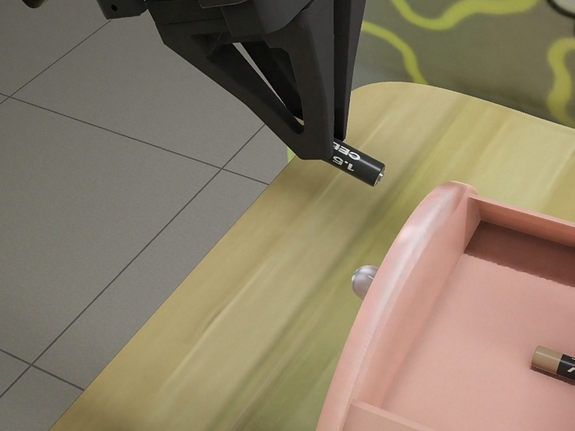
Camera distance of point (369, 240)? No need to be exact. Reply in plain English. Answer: About 79 cm.
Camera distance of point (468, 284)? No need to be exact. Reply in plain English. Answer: About 50 cm.
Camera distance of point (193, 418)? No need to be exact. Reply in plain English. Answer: About 66 cm.
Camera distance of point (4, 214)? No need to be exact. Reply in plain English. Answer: About 198 cm.
